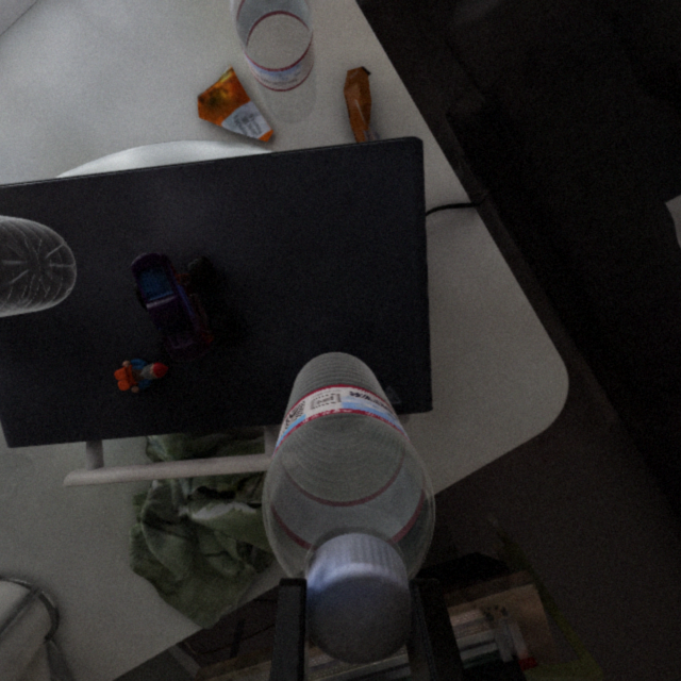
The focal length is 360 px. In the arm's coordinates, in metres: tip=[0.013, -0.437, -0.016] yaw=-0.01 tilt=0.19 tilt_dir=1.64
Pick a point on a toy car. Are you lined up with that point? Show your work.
Toy car: at (168, 291)
Going straight down, the gripper lands at: (353, 561)
Offset right in the picture ≈ -0.106 m
Offset up in the picture ≈ 0.070 m
Picture right, in the arm's axes = (cos(yaw), sin(yaw)) = (cos(-0.01), sin(-0.01)) = (1.000, -0.010)
Picture up, in the arm's axes = (-sin(yaw), cos(yaw)) = (0.010, 1.000)
Move = offset right · picture right + offset up · picture up = -0.106 · (1.000, -0.010) + 0.070 · (0.010, 1.000) = (-0.105, 0.071) m
Target = tip + move = (0.013, -0.437) + (-0.105, 0.071) = (-0.092, -0.366) m
Distance to move = √((-0.105)² + 0.071²) = 0.127 m
Lined up (within 0.02 m)? 0.127 ≥ 0.02, so no
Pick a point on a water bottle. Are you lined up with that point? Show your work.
Water bottle: at (292, 83)
Going straight down, the gripper lands at: (353, 561)
Offset right in the picture ≈ -0.039 m
Offset up in the picture ≈ 0.250 m
Picture right, in the arm's axes = (cos(yaw), sin(yaw)) = (cos(-0.01), sin(-0.01)) = (1.000, -0.010)
Picture up, in the arm's axes = (-sin(yaw), cos(yaw)) = (0.010, 1.000)
Move = offset right · picture right + offset up · picture up = -0.039 · (1.000, -0.010) + 0.250 · (0.010, 1.000) = (-0.036, 0.250) m
Target = tip + move = (0.013, -0.437) + (-0.036, 0.250) = (-0.023, -0.187) m
Distance to move = √((-0.036)² + 0.250²) = 0.253 m
Lined up (within 0.02 m)? 0.253 ≥ 0.02, so no
